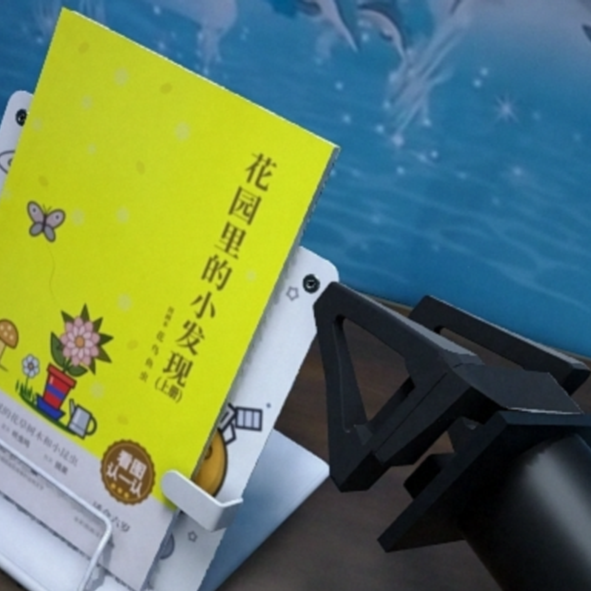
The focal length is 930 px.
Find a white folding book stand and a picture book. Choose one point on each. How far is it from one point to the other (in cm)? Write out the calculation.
White folding book stand: pixel (216, 507), depth ≈ 43.6 cm
Picture book: pixel (183, 170), depth ≈ 43.5 cm
Difference in the image plane ≈ 15.9 cm
Depth difference = 43.6 - 43.5 = 0.1 cm
Total distance = sqrt(difference in the image plane^2 + depth difference^2) = sqrt(15.9^2 + 0.1^2) = 15.9 cm
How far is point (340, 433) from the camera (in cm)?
33.6
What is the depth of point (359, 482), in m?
0.34
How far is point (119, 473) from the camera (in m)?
0.47
